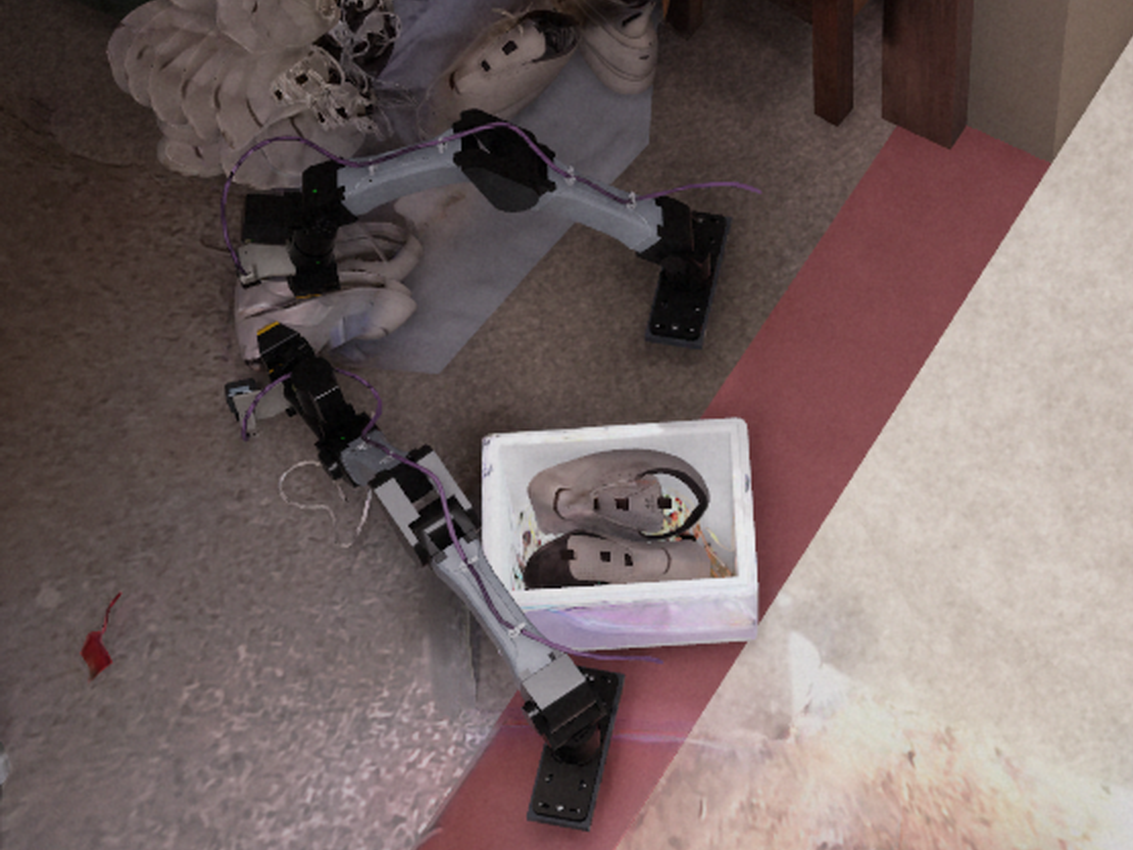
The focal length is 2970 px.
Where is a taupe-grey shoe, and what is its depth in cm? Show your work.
Position in the image: (617, 483)
Edge pixels: (526, 494), (709, 494)
Apparent span = 709 − 526 = 183 px
Physical span ≈ 24.2 cm
Distance from the camera = focal length × physical span / apparent span = 2970 × 24.2 / 183 = 392.8 cm
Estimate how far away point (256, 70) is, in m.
4.14
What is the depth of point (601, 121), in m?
4.34
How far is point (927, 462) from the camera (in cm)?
404.2
